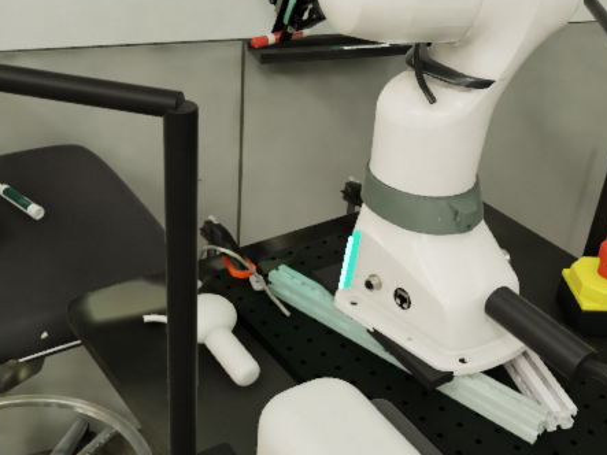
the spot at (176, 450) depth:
25.0 in
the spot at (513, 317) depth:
28.4 in
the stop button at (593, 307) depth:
34.2 in
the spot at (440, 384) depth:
29.8 in
